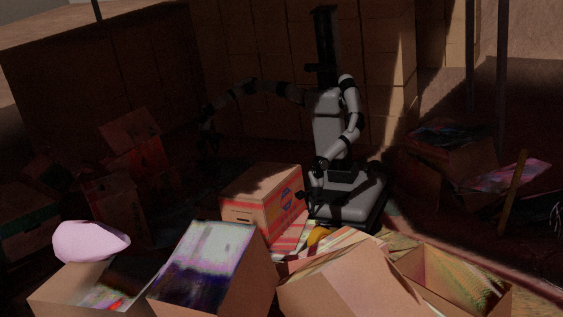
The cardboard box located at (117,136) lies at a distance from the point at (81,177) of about 0.44 m.
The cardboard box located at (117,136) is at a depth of 3.42 m.
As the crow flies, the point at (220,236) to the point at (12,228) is 1.59 m.
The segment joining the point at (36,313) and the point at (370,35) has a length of 2.75 m.
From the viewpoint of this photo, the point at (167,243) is 3.32 m away.
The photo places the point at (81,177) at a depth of 3.62 m.
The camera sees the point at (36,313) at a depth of 1.83 m.
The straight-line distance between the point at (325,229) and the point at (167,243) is 1.11 m.
